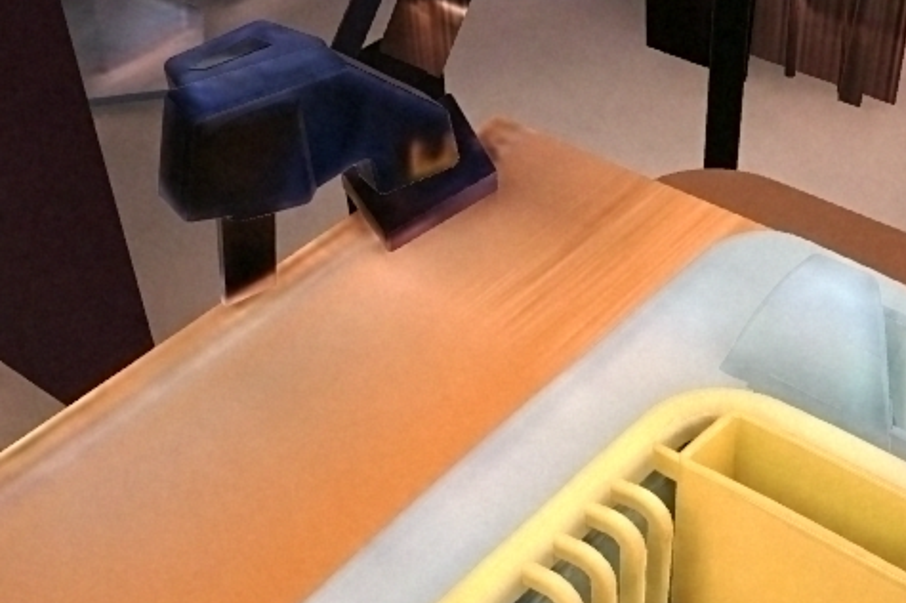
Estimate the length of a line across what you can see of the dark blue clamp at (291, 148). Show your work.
Physical size ~ 8.0 cm
Endpoints: (178, 215), (404, 83)
Size in the image = sqrt((404 - 178)**2 + (215 - 83)**2) = 262 px
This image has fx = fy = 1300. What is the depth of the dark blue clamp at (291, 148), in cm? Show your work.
Distance from the camera = focal length * physical size / size in the image = 1300 * 8.0 / 262 = 39.7 cm
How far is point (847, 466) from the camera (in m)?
0.243
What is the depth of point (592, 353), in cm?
28.0
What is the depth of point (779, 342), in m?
0.265
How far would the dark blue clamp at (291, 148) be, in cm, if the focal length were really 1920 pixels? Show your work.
Distance from the camera = focal length * physical size / size in the image = 1920 * 8.0 / 262 = 58.6 cm
